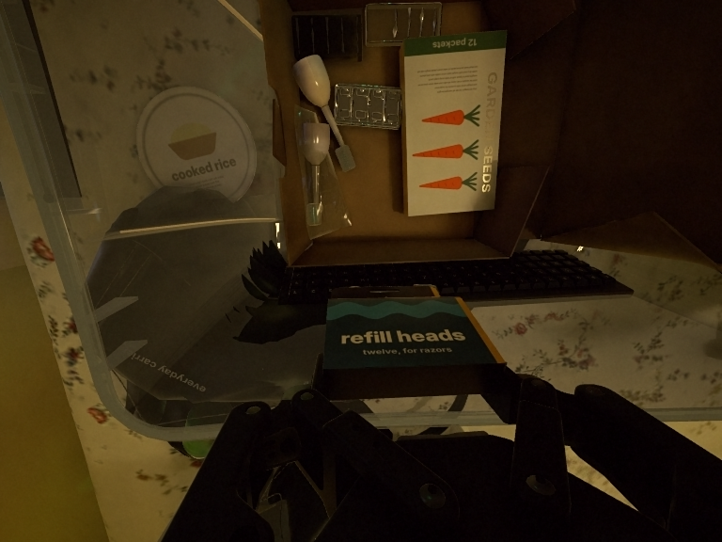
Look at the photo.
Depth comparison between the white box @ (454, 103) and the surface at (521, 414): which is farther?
white box @ (454, 103)

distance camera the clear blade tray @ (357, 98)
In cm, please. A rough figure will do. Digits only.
33

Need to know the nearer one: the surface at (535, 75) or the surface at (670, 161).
surface at (670, 161)

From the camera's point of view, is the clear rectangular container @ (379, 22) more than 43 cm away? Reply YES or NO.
NO

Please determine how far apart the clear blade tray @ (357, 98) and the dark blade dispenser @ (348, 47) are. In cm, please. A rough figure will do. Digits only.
5

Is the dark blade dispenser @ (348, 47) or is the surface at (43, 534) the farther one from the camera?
surface at (43, 534)

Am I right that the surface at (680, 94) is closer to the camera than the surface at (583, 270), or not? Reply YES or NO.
YES

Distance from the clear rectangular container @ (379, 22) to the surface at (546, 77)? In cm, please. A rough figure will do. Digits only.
20

